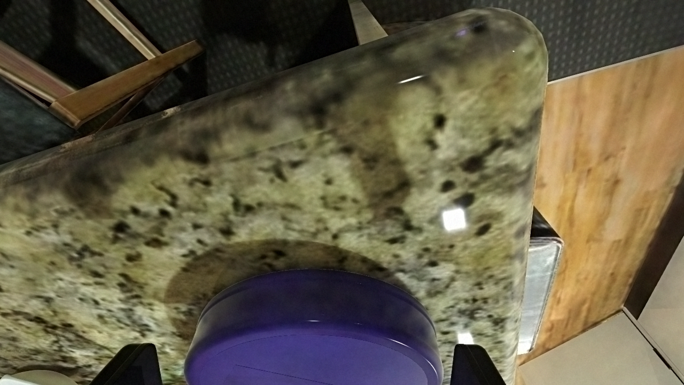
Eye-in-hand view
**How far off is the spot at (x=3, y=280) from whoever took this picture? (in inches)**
About 4.6 in

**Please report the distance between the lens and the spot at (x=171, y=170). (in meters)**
About 0.087 m

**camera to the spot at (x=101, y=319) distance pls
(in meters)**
About 0.135 m

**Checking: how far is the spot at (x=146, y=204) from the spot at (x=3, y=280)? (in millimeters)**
About 83 mm

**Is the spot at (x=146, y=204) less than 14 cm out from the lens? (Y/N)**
Y

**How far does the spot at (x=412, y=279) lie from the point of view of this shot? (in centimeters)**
About 11.8 cm

